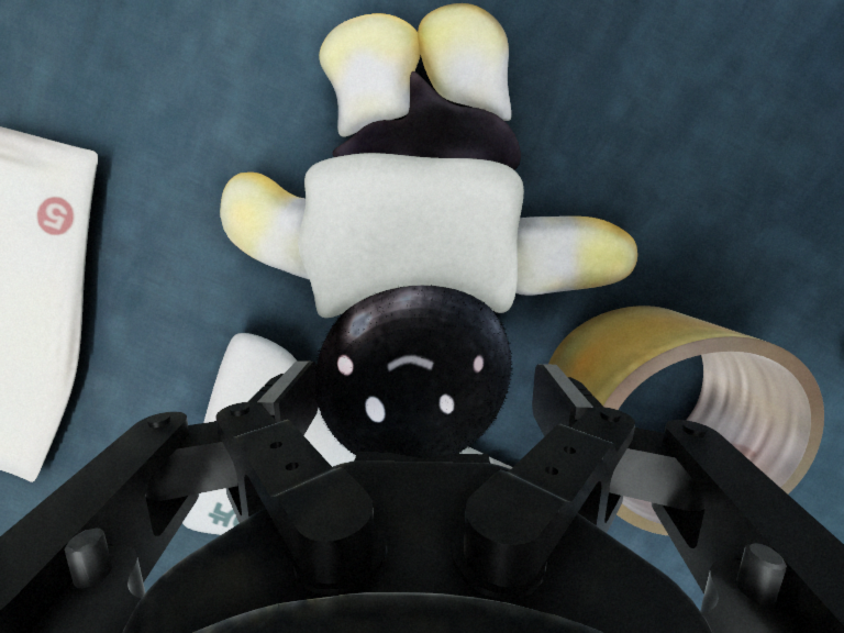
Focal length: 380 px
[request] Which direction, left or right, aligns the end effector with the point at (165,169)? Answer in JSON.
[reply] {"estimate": "left"}
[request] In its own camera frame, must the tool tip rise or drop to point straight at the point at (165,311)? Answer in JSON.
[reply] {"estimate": "up"}
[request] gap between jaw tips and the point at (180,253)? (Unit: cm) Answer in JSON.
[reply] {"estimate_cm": 13.9}
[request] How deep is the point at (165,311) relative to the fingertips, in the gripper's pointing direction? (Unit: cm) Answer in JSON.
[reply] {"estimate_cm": 4.5}
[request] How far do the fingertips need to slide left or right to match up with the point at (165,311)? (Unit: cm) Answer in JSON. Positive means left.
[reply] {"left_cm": 13.6}
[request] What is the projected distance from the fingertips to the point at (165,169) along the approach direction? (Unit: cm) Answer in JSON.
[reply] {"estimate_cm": 4.6}
